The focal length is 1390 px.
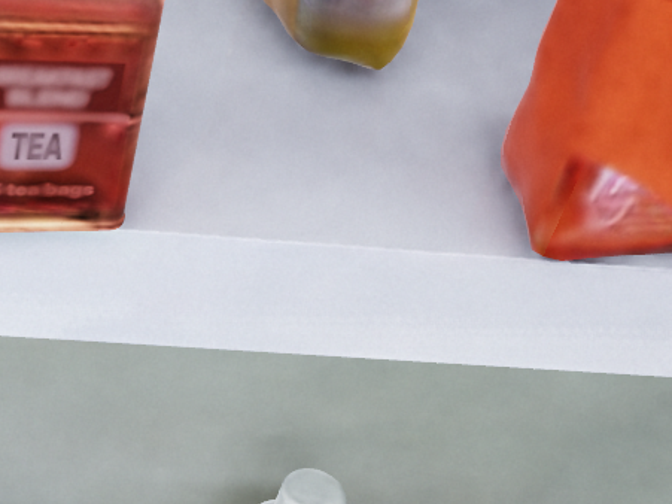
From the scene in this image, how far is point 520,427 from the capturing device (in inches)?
28.85

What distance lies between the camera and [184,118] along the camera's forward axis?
37.3 centimetres

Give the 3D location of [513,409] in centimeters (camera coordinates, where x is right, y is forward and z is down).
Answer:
(8.7, 72.2, 7.8)

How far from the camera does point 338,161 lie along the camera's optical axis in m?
0.375

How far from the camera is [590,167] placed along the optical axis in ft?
1.119

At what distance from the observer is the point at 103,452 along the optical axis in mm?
696

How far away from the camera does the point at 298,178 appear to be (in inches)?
14.40

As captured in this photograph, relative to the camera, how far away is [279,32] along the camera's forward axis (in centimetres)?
41.7

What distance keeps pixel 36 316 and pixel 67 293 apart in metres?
0.011

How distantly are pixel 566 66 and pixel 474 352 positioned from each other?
8.4 centimetres

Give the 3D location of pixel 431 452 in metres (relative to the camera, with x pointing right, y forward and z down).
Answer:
(0.047, 0.736, 0.102)

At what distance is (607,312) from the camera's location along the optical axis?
382 mm
